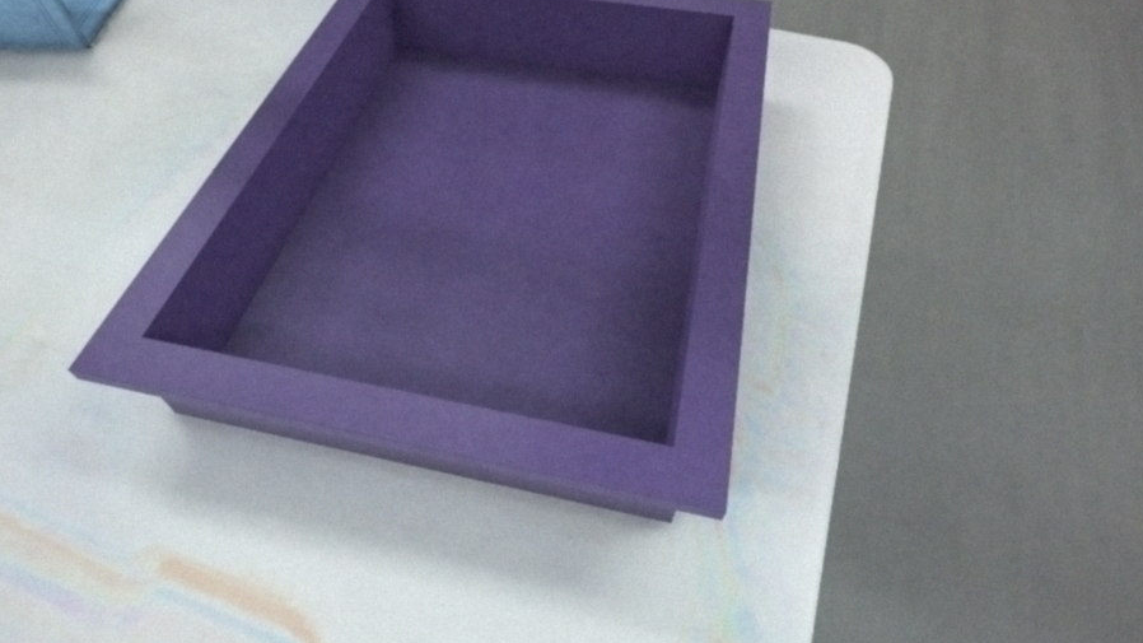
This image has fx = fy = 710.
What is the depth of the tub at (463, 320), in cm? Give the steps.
Actual size ≈ 27.6 cm
Edges: (188, 203), (748, 264)
Apparent size = √((748 - 188)² + (264 - 203)²) = 563 px
Distance from the camera = focal length · actual size / apparent size = 710 · 27.6 / 563 = 34.8 cm
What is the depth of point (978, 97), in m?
1.66
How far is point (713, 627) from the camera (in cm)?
29.0
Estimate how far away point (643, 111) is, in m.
0.47
